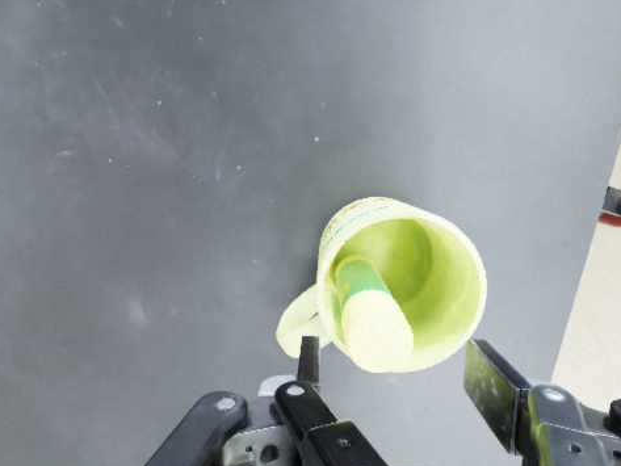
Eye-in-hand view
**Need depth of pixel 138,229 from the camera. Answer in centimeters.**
29.8 centimeters.

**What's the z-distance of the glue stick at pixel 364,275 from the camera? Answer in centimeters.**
23.5 centimeters.

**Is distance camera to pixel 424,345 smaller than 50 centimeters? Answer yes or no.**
Yes.

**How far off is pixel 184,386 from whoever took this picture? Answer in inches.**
12.5 inches.

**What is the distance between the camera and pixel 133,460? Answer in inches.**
13.0 inches.

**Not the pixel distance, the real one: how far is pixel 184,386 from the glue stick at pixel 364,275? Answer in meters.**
0.183 meters.

